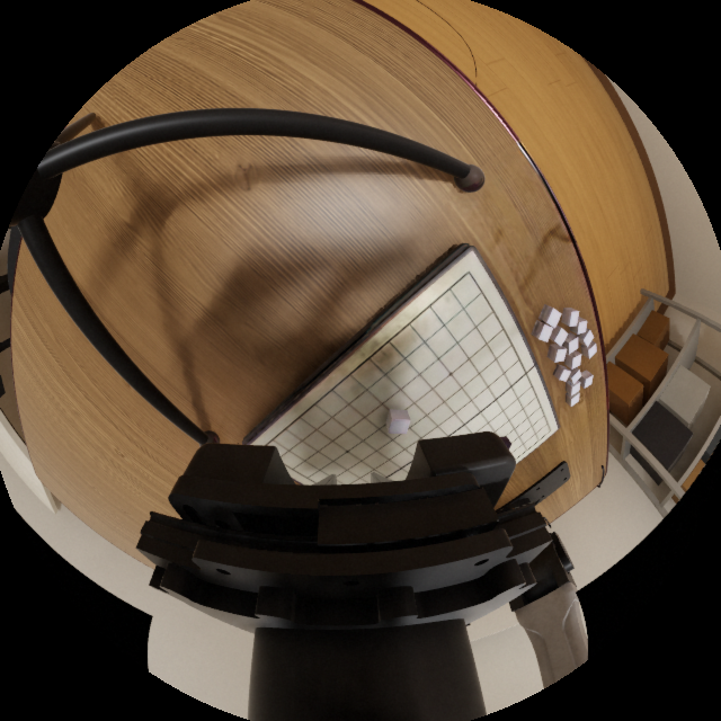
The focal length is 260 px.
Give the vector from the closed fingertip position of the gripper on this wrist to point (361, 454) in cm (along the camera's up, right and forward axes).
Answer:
(1.0, 0.5, 1.6)

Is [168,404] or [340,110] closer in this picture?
[340,110]

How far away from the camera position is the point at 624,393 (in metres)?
0.825

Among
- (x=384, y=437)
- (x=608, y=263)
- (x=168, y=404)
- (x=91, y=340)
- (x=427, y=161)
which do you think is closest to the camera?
(x=91, y=340)

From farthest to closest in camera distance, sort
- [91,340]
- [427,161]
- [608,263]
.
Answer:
[608,263] → [427,161] → [91,340]

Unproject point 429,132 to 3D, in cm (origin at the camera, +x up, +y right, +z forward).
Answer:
(12.3, 3.7, 9.8)

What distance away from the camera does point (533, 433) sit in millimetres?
180

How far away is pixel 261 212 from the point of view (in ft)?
0.371

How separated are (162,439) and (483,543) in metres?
0.244

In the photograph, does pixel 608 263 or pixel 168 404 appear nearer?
pixel 168 404

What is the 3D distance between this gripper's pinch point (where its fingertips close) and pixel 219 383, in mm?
107

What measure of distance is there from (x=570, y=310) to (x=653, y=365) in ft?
5.014

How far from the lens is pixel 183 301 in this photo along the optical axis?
0.128 metres

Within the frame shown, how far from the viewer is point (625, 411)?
0.834 meters

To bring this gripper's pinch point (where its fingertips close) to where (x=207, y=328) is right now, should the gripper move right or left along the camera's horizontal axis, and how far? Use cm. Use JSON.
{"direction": "left", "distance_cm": 8.8}

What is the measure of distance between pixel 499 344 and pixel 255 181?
0.541 feet

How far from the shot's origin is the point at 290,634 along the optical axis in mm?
29

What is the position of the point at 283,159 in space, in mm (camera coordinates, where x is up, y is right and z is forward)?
(103, -40, 101)

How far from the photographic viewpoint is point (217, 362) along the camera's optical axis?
0.148 m

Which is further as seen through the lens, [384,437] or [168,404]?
[384,437]

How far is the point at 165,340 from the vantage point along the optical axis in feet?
0.451

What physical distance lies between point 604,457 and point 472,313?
15.99 inches

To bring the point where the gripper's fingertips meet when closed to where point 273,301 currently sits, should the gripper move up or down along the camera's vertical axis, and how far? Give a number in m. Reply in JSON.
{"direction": "up", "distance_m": 0.107}

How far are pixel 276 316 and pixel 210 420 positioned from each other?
9.9cm

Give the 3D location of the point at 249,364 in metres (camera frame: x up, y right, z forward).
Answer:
(-0.002, -0.068, 0.150)

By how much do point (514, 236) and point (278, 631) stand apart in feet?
0.646

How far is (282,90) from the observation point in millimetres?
80
